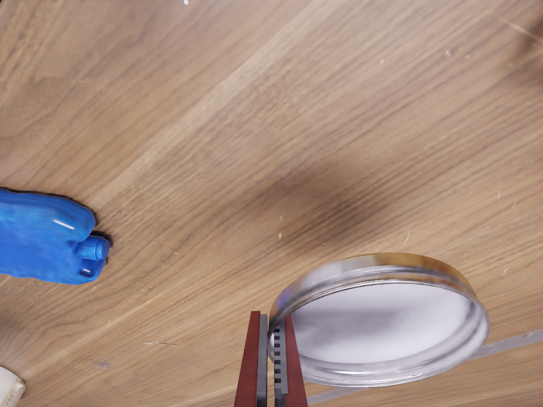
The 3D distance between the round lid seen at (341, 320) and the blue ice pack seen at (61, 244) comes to 23 centimeters.
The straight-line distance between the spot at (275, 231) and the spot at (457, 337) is 16 centimeters.
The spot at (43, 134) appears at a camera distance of 26 centimeters.
